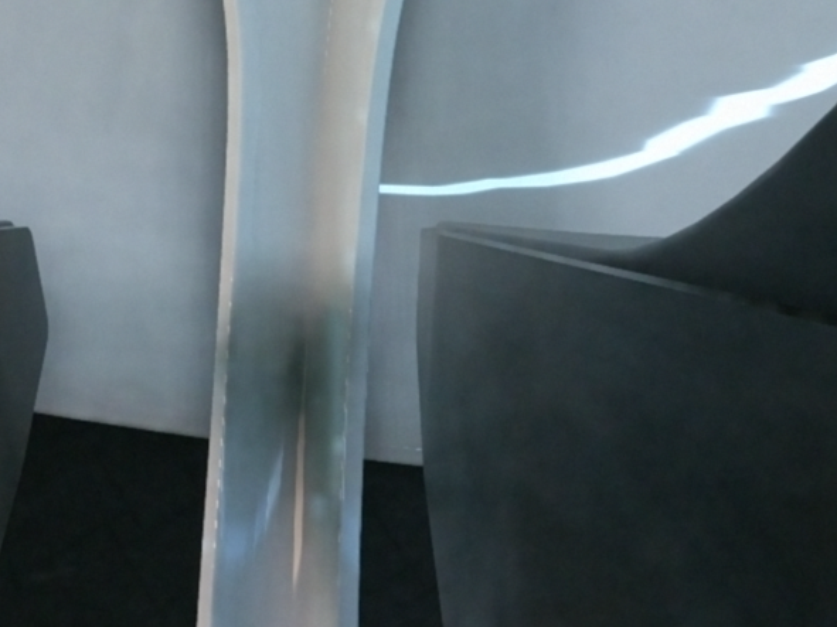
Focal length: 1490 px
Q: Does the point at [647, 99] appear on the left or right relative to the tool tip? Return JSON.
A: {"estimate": "right"}
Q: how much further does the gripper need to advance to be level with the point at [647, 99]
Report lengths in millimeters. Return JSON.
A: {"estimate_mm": 32}
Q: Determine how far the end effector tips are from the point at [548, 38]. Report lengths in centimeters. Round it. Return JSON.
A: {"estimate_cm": 5}
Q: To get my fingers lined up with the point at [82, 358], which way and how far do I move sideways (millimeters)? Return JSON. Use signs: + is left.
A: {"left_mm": 15}
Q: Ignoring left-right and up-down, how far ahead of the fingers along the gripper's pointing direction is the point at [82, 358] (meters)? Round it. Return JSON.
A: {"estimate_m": 0.01}
